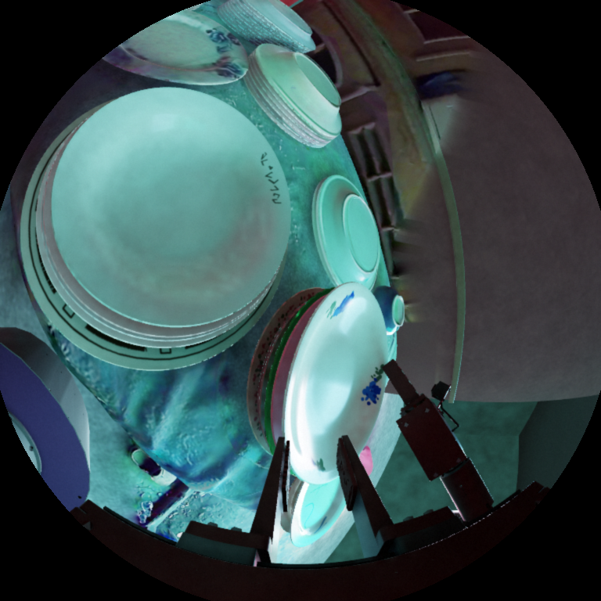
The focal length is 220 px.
Looking through the camera, the spot at (x=277, y=476) is about 0.07 metres away.
Of the green plate at (x=299, y=314) and the spot at (x=59, y=308), the one sitting further away is the green plate at (x=299, y=314).
Of the upturned plate at (x=354, y=224) and the floral rim plate at (x=234, y=69), the more remote from the camera is the upturned plate.
The actual distance between the upturned plate at (x=354, y=224) and the upturned soup dish at (x=305, y=97) is close to 0.23 metres.
When the spot at (x=339, y=334) and the spot at (x=74, y=227) are compared by distance to the camera, the closer is the spot at (x=74, y=227).
